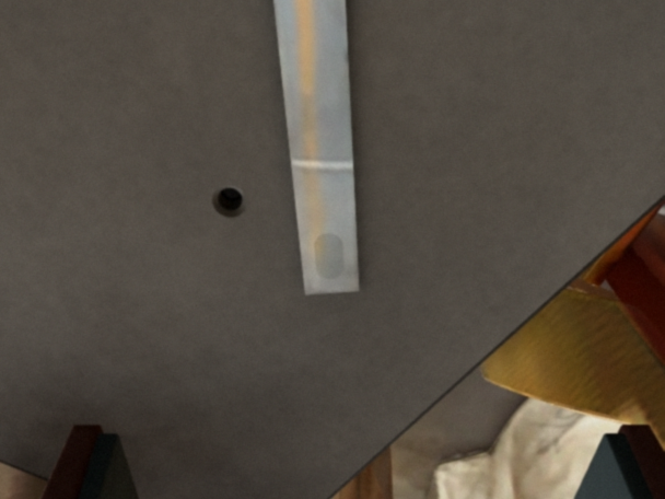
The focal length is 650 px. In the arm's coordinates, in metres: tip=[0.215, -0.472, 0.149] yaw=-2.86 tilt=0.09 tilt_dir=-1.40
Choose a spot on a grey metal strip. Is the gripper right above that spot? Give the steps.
Grey metal strip: at (310, 71)
Spot straight below the gripper: (332, 146)
Error right in the picture: about -0.008 m
Error up in the picture: about 0.025 m
Picture right, in the arm's axes = (cos(yaw), sin(yaw)) = (cos(-2.86), sin(-2.86)) = (-0.961, -0.278)
Picture up, in the arm's axes = (-sin(yaw), cos(yaw)) = (0.278, -0.961)
Move = error right * picture right + error up * picture up = -0.008 * (-0.961, -0.278) + 0.025 * (0.278, -0.961) = (0.015, -0.022) m
Target = tip + move = (0.215, -0.472) + (0.015, -0.022) = (0.230, -0.494) m
Length of the move = sqrt(0.015^2 + (-0.022)^2) = 0.027 m
Lined up (within 0.02 m)? 0.027 >= 0.02, so no
